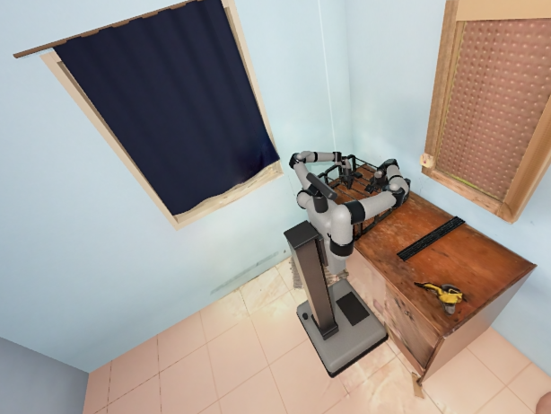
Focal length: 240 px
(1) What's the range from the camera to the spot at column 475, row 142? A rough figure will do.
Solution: about 108 cm
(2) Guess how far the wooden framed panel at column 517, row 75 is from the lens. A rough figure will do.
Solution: about 82 cm
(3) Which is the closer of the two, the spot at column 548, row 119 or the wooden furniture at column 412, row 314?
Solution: the spot at column 548, row 119
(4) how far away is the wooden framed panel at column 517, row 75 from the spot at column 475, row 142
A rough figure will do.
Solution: about 32 cm
